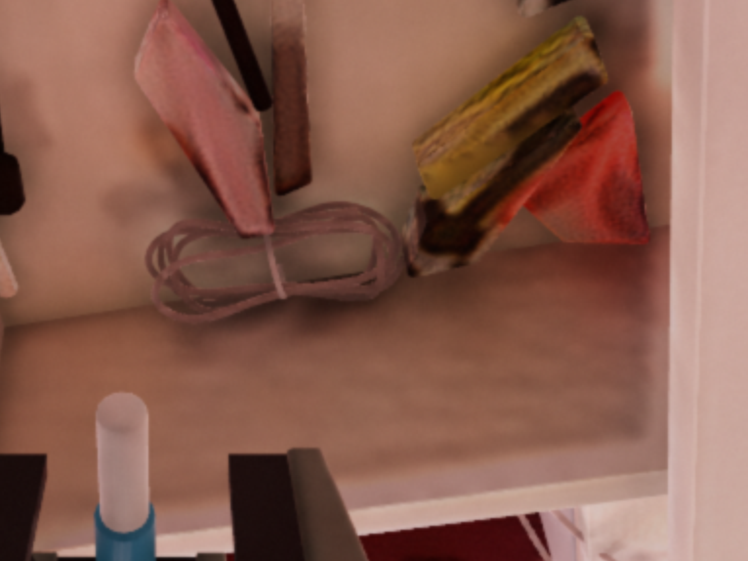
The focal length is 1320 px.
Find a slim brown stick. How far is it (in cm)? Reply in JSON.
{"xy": [299, 174], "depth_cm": 40.0}
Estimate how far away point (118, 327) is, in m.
0.430
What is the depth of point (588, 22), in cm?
37.3
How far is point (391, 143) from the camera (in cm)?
39.7
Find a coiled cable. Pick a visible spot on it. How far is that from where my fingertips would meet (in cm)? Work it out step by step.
Where the fingertips would meet: pixel (137, 534), depth ≈ 17.0 cm
Coiled cable: pixel (385, 274), depth ≈ 41.2 cm
Forward = object depth - fingertip depth = 41.2 - 17.0 = 24.2 cm
Right of the fingertips ≈ 7.0 cm
Down from the fingertips ≈ -0.2 cm
Total distance = √(forward² + right² + down²) = √(24.2² + 7.0² + (-0.2)²) = 25.2 cm
